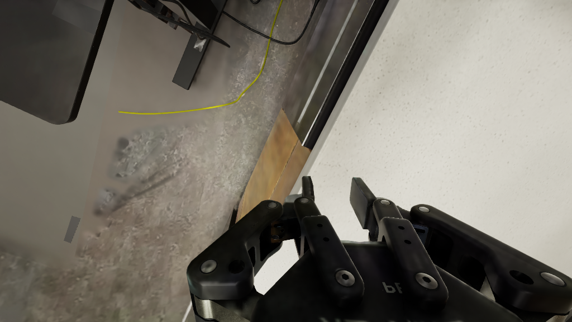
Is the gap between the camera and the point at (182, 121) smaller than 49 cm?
No
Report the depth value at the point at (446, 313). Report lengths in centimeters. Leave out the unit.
6.4
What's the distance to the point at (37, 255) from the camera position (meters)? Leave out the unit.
1.249
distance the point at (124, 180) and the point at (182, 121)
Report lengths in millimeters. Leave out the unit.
461
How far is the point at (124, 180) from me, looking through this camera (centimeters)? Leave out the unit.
114.4
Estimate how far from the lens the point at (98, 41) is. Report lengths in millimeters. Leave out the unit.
273
